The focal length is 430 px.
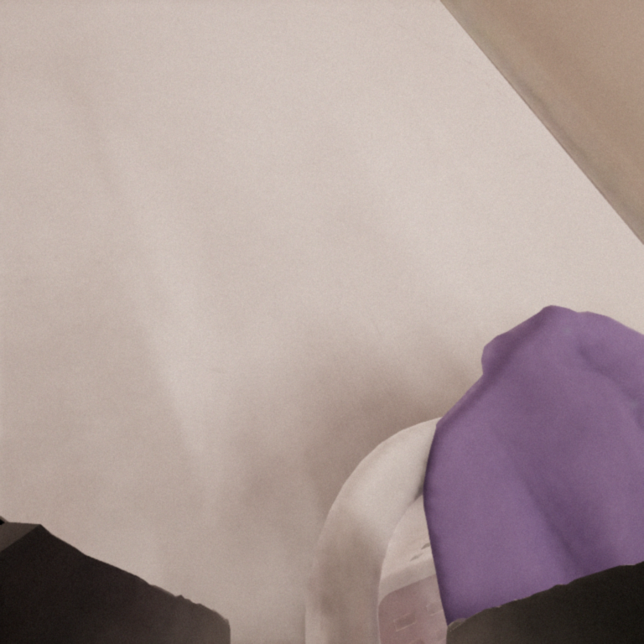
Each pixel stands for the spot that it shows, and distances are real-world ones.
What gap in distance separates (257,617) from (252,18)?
1.313 ft

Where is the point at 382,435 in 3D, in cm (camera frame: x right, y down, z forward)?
(2.9, 5.5, 20.8)

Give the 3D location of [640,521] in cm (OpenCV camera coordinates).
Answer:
(6.6, 4.2, 9.0)

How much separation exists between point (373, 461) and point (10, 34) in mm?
329

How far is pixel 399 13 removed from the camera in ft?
1.392

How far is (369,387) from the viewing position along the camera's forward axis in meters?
0.218

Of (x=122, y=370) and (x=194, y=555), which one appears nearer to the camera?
(x=194, y=555)

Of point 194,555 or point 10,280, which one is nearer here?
point 194,555

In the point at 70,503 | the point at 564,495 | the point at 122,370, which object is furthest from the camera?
the point at 122,370

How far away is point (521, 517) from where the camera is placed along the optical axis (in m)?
0.091

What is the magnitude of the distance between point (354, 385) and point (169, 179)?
15.5cm

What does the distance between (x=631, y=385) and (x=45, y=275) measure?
8.83 inches

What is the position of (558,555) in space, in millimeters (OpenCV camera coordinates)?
(50, 50, 91)

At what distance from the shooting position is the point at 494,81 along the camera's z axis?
0.416 metres

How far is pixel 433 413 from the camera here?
22.2cm

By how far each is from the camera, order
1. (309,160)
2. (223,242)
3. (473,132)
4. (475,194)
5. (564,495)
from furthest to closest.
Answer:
(473,132), (475,194), (309,160), (223,242), (564,495)

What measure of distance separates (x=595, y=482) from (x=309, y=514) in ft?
0.393

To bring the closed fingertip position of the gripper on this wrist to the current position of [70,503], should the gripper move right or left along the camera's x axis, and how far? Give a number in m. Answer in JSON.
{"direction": "left", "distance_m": 0.096}

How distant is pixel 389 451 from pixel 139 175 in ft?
0.700

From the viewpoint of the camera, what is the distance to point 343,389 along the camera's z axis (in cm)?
21.3

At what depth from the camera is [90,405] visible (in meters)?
0.176

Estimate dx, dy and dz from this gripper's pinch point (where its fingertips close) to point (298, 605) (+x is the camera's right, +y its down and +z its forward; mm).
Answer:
(-12, 58, 89)

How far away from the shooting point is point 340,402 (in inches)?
8.26

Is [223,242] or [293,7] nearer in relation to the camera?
[223,242]

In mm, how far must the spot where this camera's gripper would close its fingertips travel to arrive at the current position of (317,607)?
6

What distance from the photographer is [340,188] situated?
28.1cm

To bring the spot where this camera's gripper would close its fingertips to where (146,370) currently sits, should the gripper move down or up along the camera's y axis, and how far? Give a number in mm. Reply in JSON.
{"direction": "up", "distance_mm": 29}
